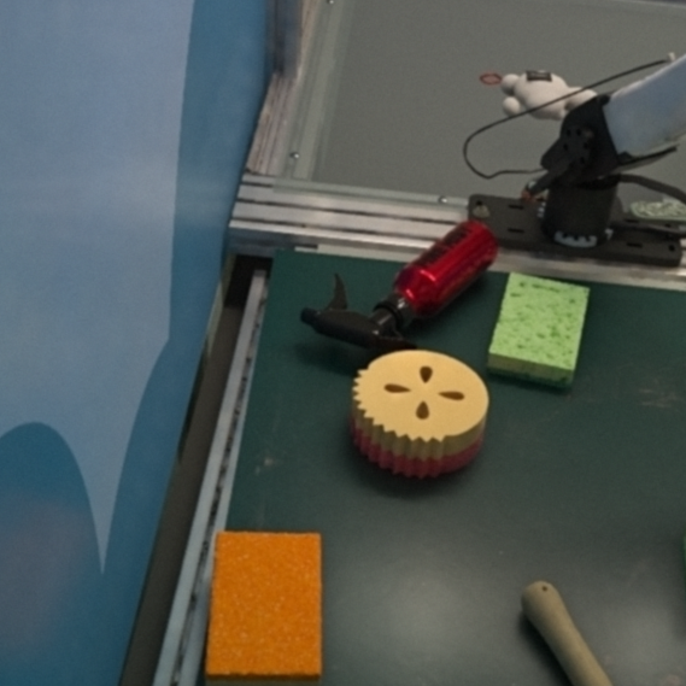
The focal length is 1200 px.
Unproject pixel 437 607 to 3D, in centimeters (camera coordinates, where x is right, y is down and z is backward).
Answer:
(6.2, 17.4, -77.7)

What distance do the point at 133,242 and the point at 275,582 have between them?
0.231 metres

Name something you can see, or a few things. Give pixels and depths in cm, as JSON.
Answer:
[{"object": "orange cleaning sponge", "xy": [262, 617], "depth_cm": 73.9}, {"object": "round cleaning sponge", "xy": [420, 405], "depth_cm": 87.7}]

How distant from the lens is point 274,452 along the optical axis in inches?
34.70

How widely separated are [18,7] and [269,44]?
877 mm

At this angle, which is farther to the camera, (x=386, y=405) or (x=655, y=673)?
(x=386, y=405)

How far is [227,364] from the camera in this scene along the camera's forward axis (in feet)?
3.507

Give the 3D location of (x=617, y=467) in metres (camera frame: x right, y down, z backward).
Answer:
(0.207, 0.093, -0.889)

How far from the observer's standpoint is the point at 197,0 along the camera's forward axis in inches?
33.45

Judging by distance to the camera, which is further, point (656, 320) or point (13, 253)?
point (656, 320)

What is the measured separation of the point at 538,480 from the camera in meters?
0.874

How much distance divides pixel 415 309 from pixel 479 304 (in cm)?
8.1

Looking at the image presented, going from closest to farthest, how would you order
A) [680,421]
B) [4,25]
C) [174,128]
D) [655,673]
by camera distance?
1. [4,25]
2. [655,673]
3. [174,128]
4. [680,421]

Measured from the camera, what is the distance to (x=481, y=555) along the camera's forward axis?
814mm

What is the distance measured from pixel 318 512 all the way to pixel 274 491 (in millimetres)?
37

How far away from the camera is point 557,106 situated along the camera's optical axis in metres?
1.277

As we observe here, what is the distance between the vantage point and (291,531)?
0.823 meters

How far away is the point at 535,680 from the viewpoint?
2.413ft
